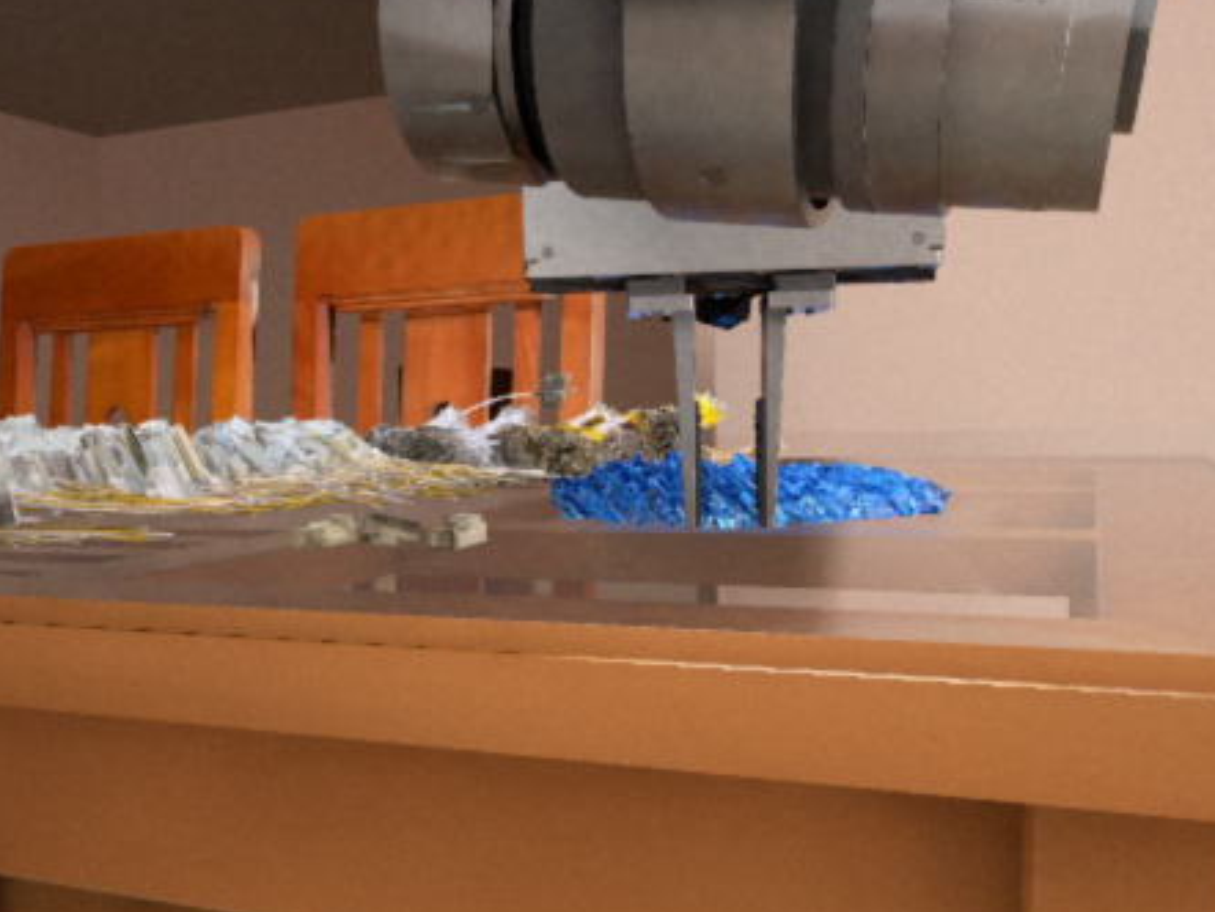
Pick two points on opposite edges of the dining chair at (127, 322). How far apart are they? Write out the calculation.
Real size ≈ 22.4 cm
Opposite edges: (123, 409), (132, 233)
Size in pixels = sqrt((132 - 123)^2 + (409 - 233)^2) = 176 px
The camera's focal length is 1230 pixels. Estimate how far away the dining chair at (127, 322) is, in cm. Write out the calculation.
Depth = focal length * real size / size in pixels = 1230 * 22.4 / 176 = 156.5 cm
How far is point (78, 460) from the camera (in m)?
0.656
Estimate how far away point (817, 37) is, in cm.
22.2
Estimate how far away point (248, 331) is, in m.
1.519
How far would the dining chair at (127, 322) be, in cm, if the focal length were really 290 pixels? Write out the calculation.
Depth = focal length * real size / size in pixels = 290 * 22.4 / 176 = 36.9 cm
